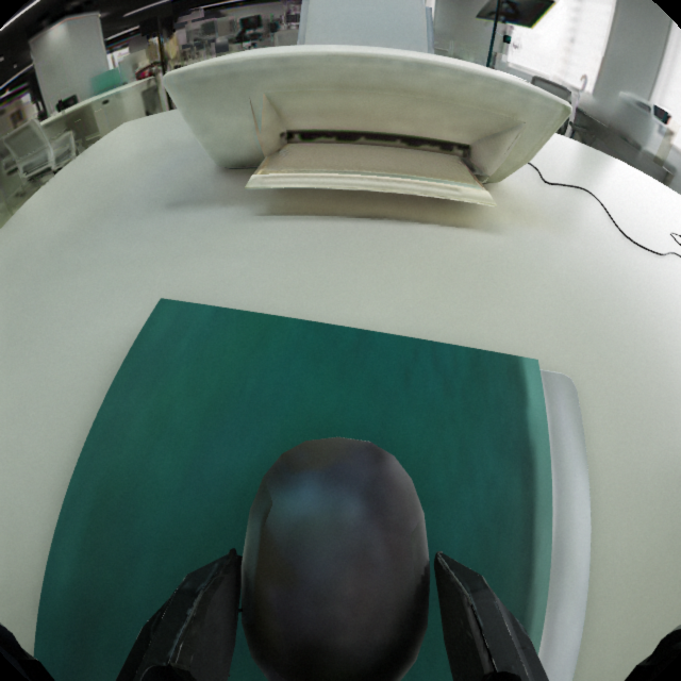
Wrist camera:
Euclidean distance pixel (x=395, y=327) to the white printer located at (x=324, y=93)	8.9in
point-to-point distance pixel (x=167, y=560)–the black rounded oval block located at (x=358, y=530)	3.8in
the white printer located at (x=324, y=93) range from camera	9.1in
the black rounded oval block located at (x=358, y=530) z-depth	3.1in
estimated depth of pixel (x=167, y=560)	4.1in
